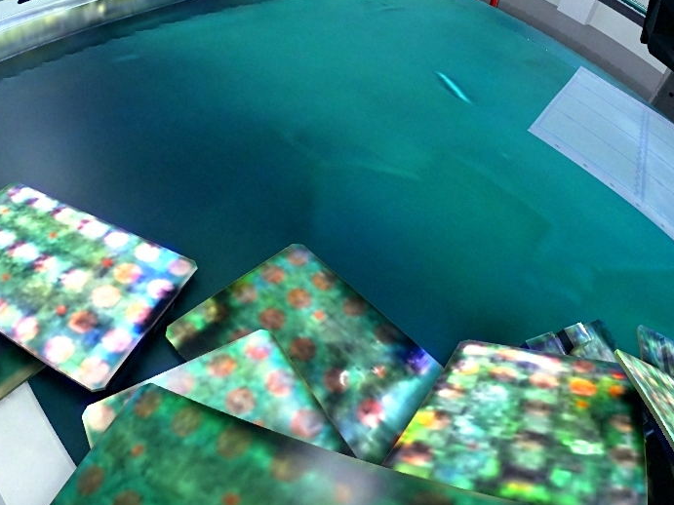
(1) Need depth of point column 144, row 18 from the camera. In centimeters, please. Roughly is fine. Reply in plain English.
Solution: Looking through the camera, point column 144, row 18 is about 20 centimetres away.
(2) What distance separates point column 229, row 277 from the camera (centimeters)? Roughly is fine. Reply in plain English.
Solution: The distance from the camera to point column 229, row 277 is 10 centimetres.
(3) What's the camera depth reading for point column 375, row 345 (centimeters)? Roughly is fine. Reply in plain English.
Solution: The depth of point column 375, row 345 is 9 centimetres.
(4) So how far away from us is point column 251, row 167 in this picture (centimeters)? Roughly is fine. Reply in plain English.
Solution: From the viewpoint of this photo, point column 251, row 167 is 13 centimetres away.
(5) nearer the camera? point column 551, row 420 or point column 337, row 361
Reply in plain English.
Solution: In the comparison between point column 551, row 420 and point column 337, row 361, the closer to the camera is point column 551, row 420.
(6) Depth reading at point column 215, row 357 (centimeters)? Roughly is fine. Reply in plain English.
Solution: Point column 215, row 357 lies at roughly 8 centimetres from the camera.
(7) Checking: how far is point column 229, row 277 from point column 375, row 345 (centimeters)? Roughly is fine. Reply in plain English.
Solution: Point column 375, row 345 lies at a distance from point column 229, row 277 of about 4 centimetres.
(8) What is the true 3D distance from point column 144, row 18 to point column 215, row 357 (centimeters)? Roughly is fine. Reply in plain English.
Solution: The distance separating point column 144, row 18 and point column 215, row 357 is roughly 21 centimetres.
